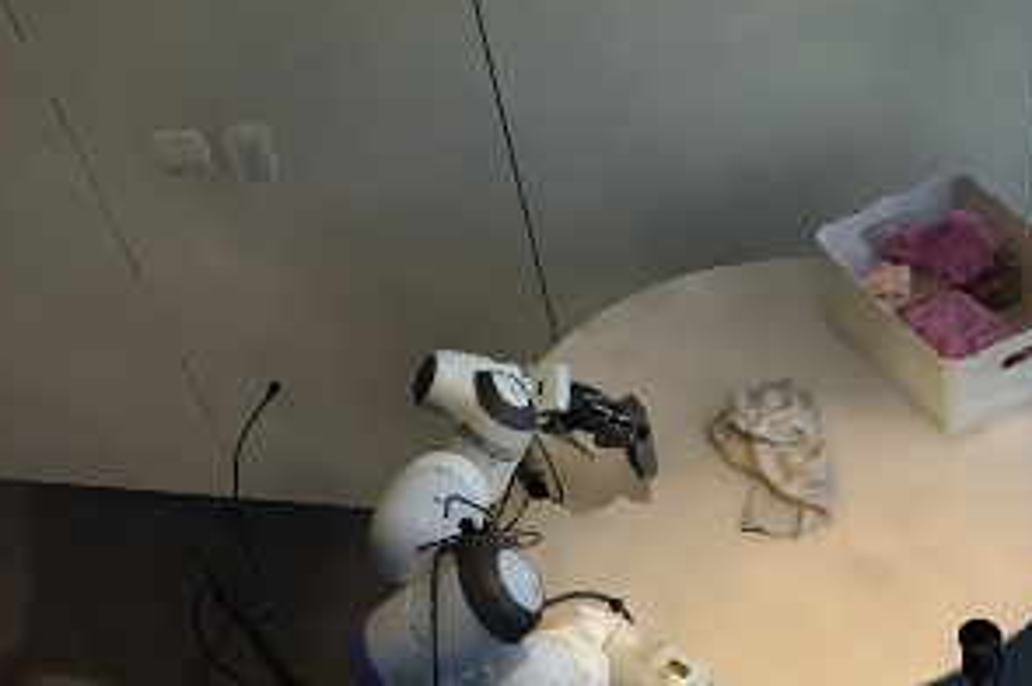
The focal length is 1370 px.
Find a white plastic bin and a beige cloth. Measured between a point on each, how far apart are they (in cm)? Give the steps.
White plastic bin: pixel (942, 386), depth ≈ 199.2 cm
Beige cloth: pixel (799, 460), depth ≈ 203.6 cm
Difference in the image plane ≈ 22.9 cm
Depth difference = 203.6 - 199.2 = 4.4 cm
Total distance = √(difference in the image plane² + depth difference²) = √(22.9² + 4.4²) = 23.3 cm
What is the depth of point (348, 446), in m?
3.47
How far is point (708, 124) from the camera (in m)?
2.52
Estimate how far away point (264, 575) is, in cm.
353.5
